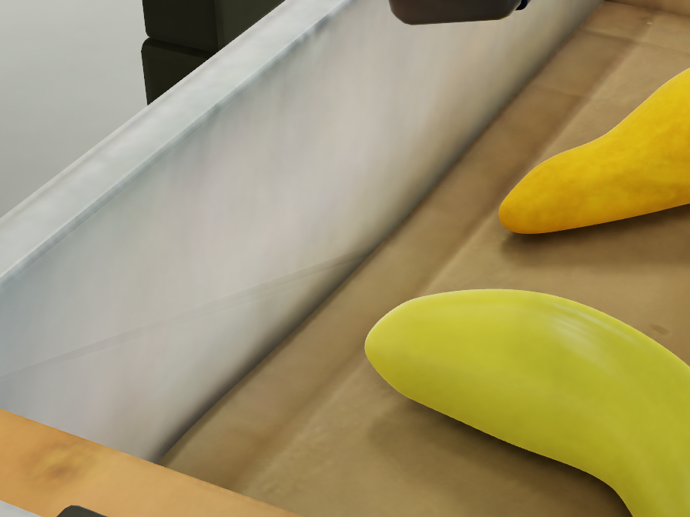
Depth-wise, the yellow banana at (639, 420) or the spot at (604, 283): which comes first? Format: JSON
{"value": "yellow banana at (639, 420)"}
Depth-wise, the spot at (358, 189) or the spot at (216, 469): which comes first? Format: JSON
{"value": "spot at (216, 469)"}
Depth-wise, the spot at (121, 510) or the spot at (17, 403): which comes first? Format: JSON
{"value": "spot at (121, 510)"}
Depth-wise, the spot at (157, 41) or the spot at (200, 432): which comes first? Format: JSON
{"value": "spot at (200, 432)"}
I'd like to know the distance between the yellow banana at (639, 420) and the spot at (17, 403). (in centimeters) Format: JSON
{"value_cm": 11.3}
